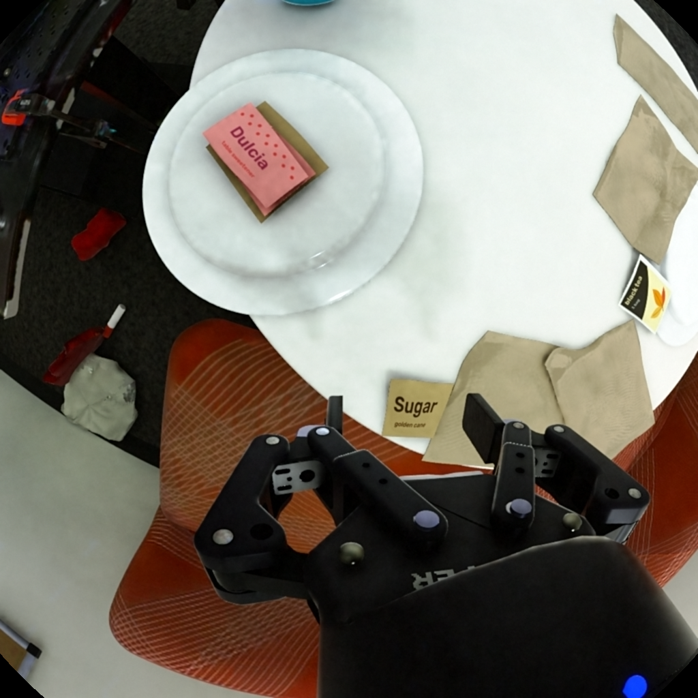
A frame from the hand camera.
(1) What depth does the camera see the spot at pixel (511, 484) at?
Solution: 0.078 meters
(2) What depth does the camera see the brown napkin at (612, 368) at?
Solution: 0.214 meters
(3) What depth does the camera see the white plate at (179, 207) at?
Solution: 0.164 meters
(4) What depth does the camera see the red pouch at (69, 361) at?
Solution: 0.740 meters
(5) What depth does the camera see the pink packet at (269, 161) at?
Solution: 0.145 meters
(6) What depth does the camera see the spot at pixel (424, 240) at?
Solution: 0.189 meters
